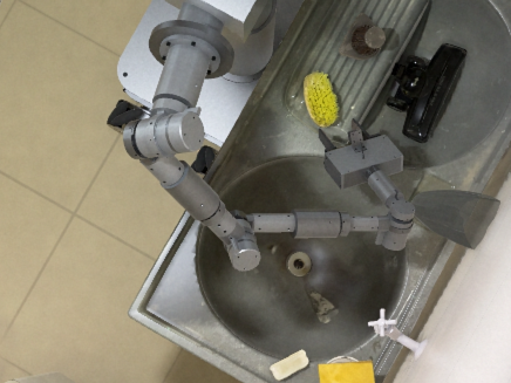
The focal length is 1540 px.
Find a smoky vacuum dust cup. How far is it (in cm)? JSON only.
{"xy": [457, 219], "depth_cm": 321.9}
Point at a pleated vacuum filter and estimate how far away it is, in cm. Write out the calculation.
Location: (363, 32)
Endpoints: (353, 58), (373, 22)
Apparent size = sqrt((373 - 353)^2 + (58 - 22)^2) = 41 px
Real size ≈ 9.5 cm
Distance from the camera = focal length * real size / apparent size = 1540 * 9.5 / 41 = 356.8 cm
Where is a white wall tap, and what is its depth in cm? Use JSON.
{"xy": [396, 336], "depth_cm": 320.6}
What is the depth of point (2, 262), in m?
4.313
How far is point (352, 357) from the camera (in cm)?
331.6
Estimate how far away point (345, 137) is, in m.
3.533
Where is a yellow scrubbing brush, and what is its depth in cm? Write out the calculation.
Location: (318, 101)
Endpoints: (312, 72), (329, 125)
Apparent size = sqrt((329 - 312)^2 + (125 - 72)^2) = 56 px
Real size ≈ 12.6 cm
Distance from the camera = focal length * real size / apparent size = 1540 * 12.6 / 56 = 346.5 cm
